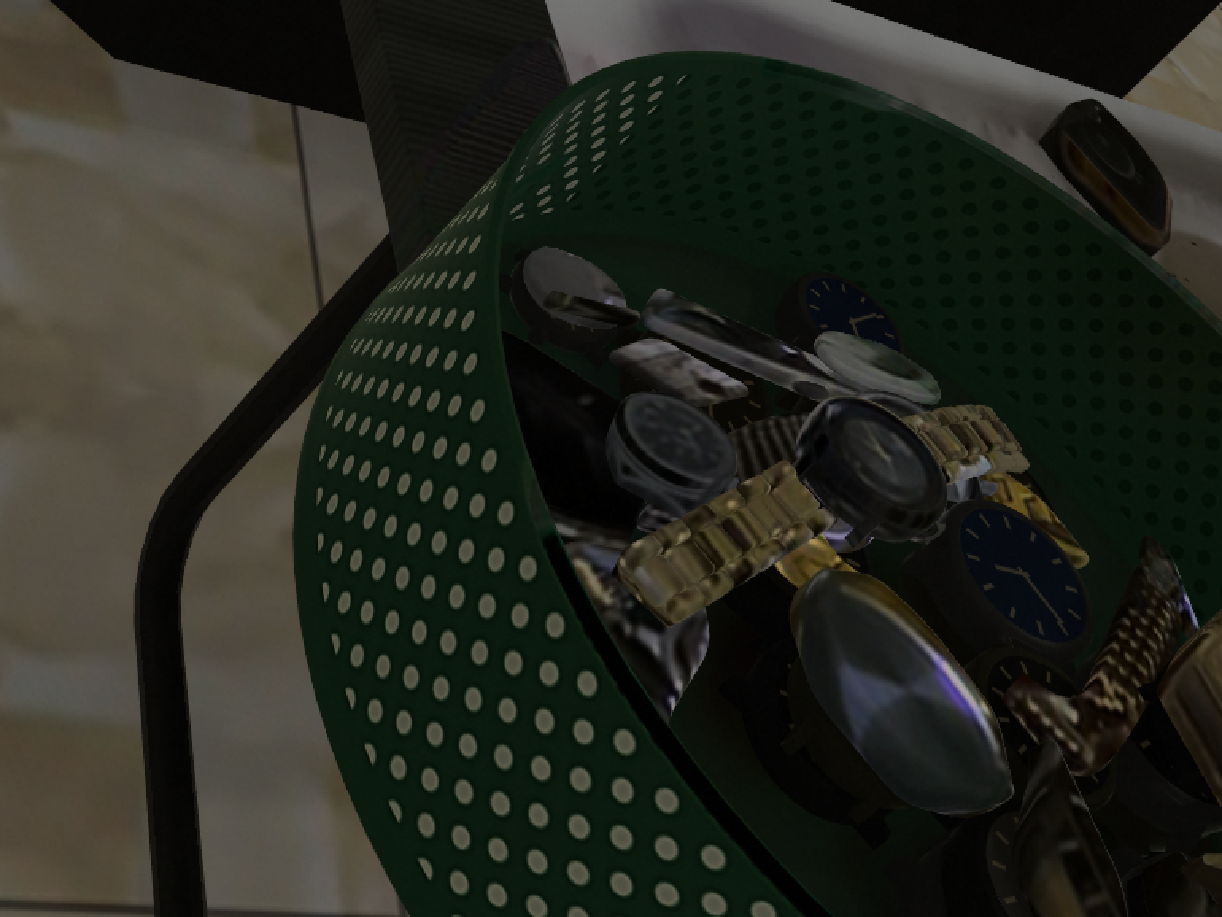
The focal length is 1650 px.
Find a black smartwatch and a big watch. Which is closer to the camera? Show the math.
Black smartwatch: pixel (1092, 148), depth ~ 52.5 cm
Big watch: pixel (941, 725), depth ~ 28.7 cm
Depths: 28.7 < 52.5
Closer: big watch
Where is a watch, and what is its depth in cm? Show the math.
Position in the image: (1041, 607)
Edge pixels: (937, 535), (1086, 648)
Apparent size = sqrt((1086 - 937)**2 + (648 - 535)**2) = 187 px
Real size ~ 3.6 cm
Distance = focal length * real size / apparent size = 1650 * 3.6 / 187 = 31.8 cm
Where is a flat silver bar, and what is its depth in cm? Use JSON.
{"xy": [671, 309], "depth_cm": 35.1}
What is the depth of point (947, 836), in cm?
30.3
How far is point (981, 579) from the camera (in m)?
0.328
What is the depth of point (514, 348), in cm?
32.5
